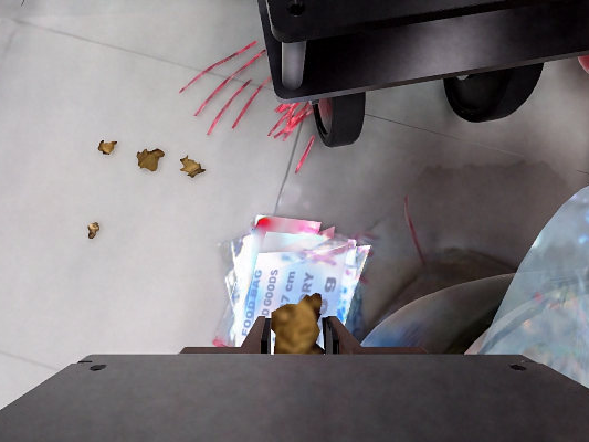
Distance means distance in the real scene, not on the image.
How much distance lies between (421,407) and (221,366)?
0.06 meters

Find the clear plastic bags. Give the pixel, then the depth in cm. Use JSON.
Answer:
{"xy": [264, 223], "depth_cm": 59.3}

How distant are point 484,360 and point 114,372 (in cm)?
11.0

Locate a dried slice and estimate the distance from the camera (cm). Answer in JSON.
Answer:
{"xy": [145, 161], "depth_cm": 60.2}

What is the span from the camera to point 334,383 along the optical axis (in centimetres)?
8.7

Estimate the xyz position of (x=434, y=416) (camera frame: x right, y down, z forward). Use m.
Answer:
(0.031, 0.043, 0.073)

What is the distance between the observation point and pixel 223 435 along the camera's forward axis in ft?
0.21

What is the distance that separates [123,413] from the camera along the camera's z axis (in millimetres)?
72

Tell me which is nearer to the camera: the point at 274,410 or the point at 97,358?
the point at 274,410

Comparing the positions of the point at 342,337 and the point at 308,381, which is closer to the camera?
the point at 308,381

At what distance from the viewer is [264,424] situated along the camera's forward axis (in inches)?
2.71

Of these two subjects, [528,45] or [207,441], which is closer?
[207,441]

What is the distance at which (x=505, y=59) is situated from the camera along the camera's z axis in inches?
13.10

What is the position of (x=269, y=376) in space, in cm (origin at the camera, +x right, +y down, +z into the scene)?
(-0.7, 4.3, 9.1)

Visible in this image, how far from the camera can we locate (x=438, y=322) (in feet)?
0.94

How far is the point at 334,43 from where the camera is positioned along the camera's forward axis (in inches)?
12.91

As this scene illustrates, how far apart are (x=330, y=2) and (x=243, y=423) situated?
259 millimetres

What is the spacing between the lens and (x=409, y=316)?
357 mm
